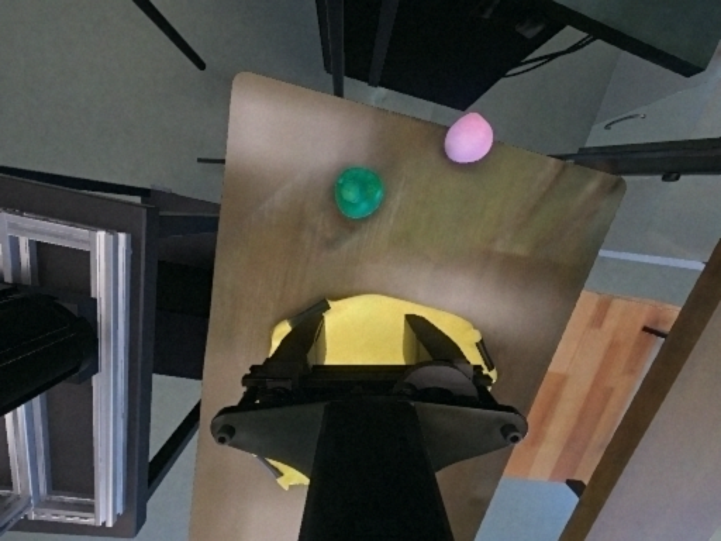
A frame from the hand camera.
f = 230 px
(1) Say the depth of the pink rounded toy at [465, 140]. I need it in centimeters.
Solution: That's 20.7 cm.
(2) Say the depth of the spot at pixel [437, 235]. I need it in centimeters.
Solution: That's 26.3 cm.
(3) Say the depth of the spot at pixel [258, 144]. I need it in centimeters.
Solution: That's 23.1 cm.
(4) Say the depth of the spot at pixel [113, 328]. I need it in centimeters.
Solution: That's 23.9 cm.
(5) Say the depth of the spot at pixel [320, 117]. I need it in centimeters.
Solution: That's 22.9 cm.
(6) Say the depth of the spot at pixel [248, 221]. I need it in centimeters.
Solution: That's 24.6 cm.
